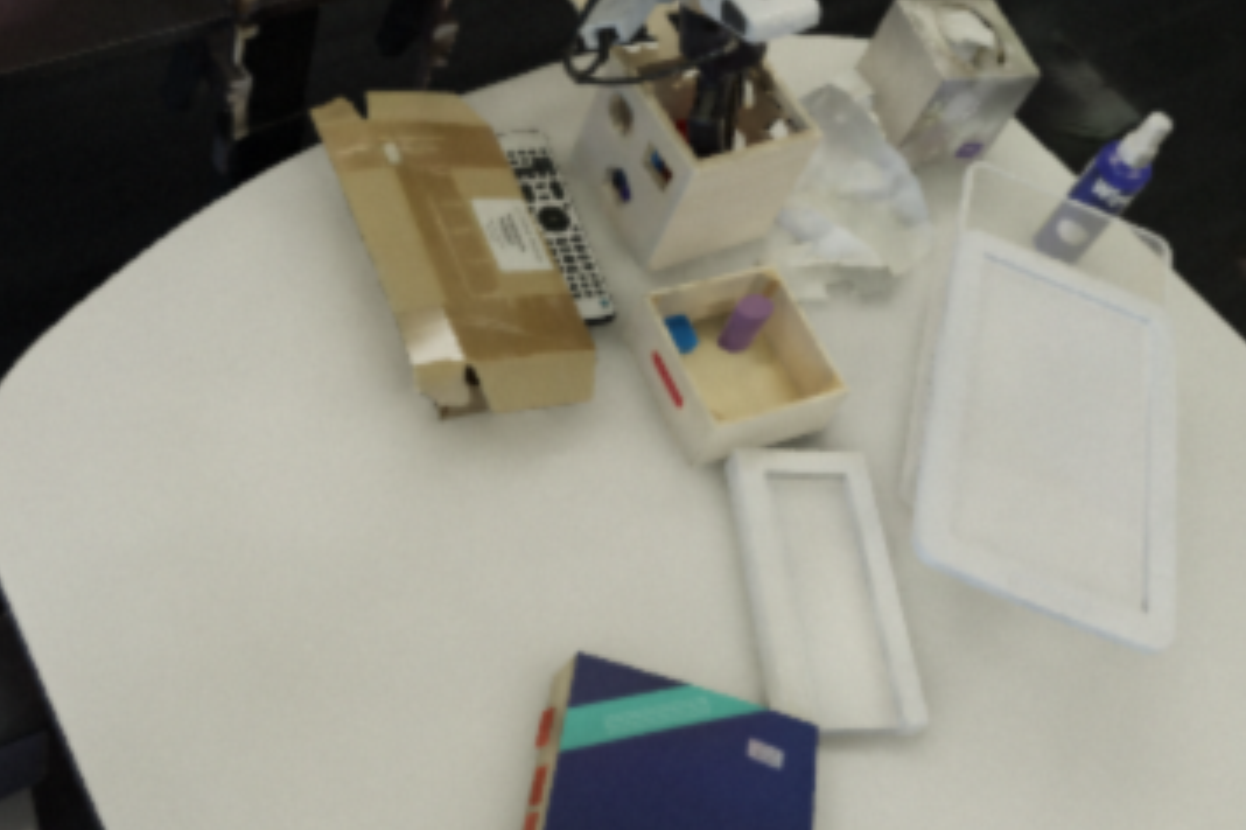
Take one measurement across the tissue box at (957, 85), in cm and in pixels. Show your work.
Actual size ≈ 15.5 cm
Edges: (879, 30), (1007, 121)
Size in the image = sqrt((1007 - 879)^2 + (121 - 30)^2) = 157 px
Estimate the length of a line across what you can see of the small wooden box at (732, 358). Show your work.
Actual size ≈ 14.9 cm
Edges: (694, 280), (775, 444)
Size in the image = sqrt((775 - 694)^2 + (444 - 280)^2) = 183 px
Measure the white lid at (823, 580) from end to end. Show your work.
Actual size ≈ 21.9 cm
Edges: (800, 452), (852, 734)
Size in the image = sqrt((852 - 800)^2 + (734 - 452)^2) = 287 px
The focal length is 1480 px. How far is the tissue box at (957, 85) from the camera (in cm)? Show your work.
Depth = focal length * actual size / size in the image = 1480 * 15.5 / 157 = 146.1 cm
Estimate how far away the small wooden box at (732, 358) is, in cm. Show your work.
Depth = focal length * actual size / size in the image = 1480 * 14.9 / 183 = 120.5 cm
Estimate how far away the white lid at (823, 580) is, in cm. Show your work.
Depth = focal length * actual size / size in the image = 1480 * 21.9 / 287 = 112.9 cm
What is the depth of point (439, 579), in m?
1.057
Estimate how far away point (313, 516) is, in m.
1.060
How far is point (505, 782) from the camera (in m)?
0.980
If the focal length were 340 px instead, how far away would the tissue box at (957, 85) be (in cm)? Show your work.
Depth = focal length * actual size / size in the image = 340 * 15.5 / 157 = 33.6 cm
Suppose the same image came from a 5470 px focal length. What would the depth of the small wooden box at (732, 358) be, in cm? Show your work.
Depth = focal length * actual size / size in the image = 5470 * 14.9 / 183 = 445.4 cm
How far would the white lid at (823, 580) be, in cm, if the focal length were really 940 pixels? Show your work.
Depth = focal length * actual size / size in the image = 940 * 21.9 / 287 = 71.7 cm
